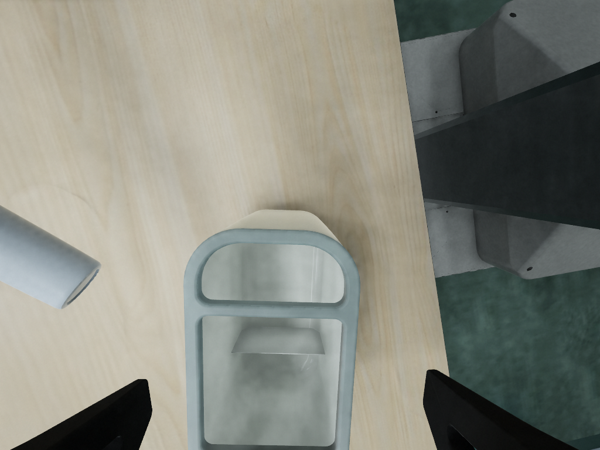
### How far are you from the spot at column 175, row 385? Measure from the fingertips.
roughly 21.6cm

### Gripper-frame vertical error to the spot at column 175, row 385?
down 12.8cm

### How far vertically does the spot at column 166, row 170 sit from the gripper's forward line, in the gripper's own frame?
up 6.1cm

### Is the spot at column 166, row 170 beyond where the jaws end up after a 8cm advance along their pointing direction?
yes

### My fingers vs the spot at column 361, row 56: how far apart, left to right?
right 5.1cm

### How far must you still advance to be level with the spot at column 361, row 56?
roughly 16.5cm

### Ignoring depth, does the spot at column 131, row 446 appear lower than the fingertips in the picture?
yes

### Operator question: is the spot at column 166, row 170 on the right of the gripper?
no

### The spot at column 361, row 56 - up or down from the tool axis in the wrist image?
up

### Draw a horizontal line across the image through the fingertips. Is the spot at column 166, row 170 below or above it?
above

